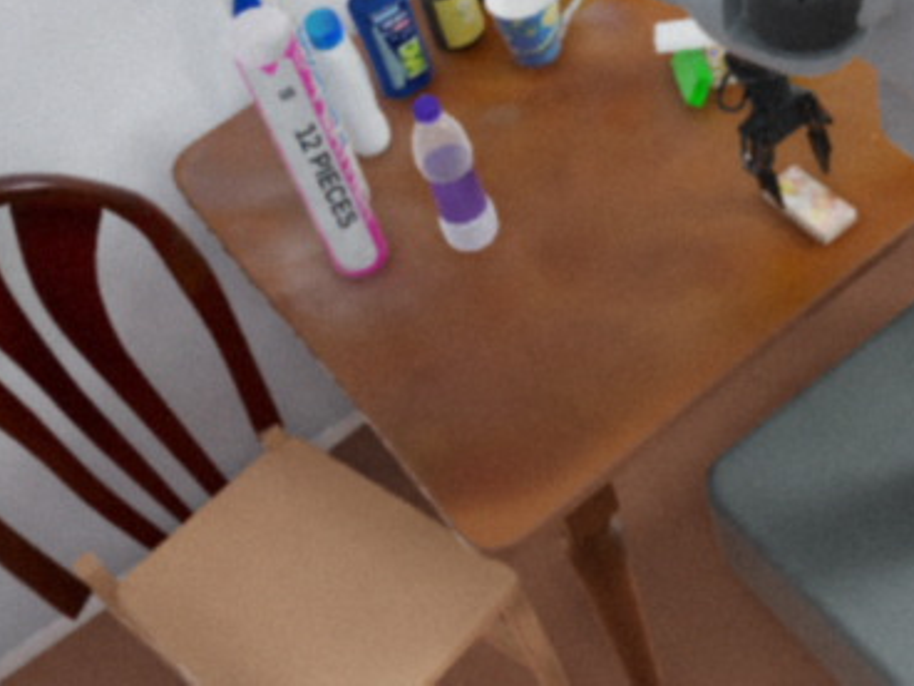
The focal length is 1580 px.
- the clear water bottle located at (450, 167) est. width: 6 cm
